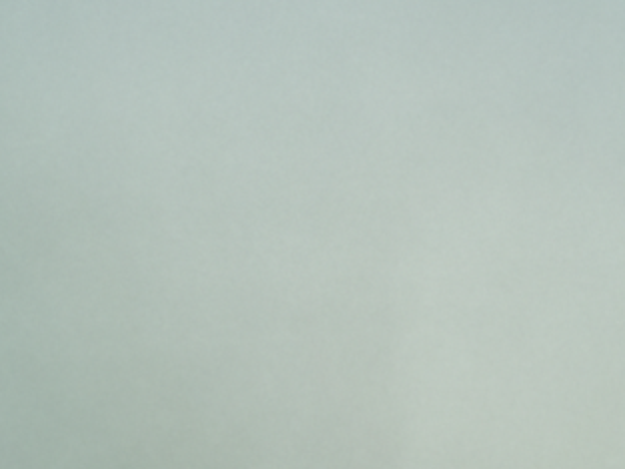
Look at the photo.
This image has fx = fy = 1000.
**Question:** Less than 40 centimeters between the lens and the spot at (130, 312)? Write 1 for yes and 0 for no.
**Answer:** 1

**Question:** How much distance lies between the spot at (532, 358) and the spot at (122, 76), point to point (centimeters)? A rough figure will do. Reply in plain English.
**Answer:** The spot at (532, 358) and the spot at (122, 76) sit about 13 centimeters from each other.

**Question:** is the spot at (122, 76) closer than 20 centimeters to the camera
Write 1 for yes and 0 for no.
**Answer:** 0

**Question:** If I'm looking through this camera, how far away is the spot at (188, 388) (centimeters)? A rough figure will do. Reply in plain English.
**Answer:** The camera's distance to the spot at (188, 388) comes out to 25 centimeters.

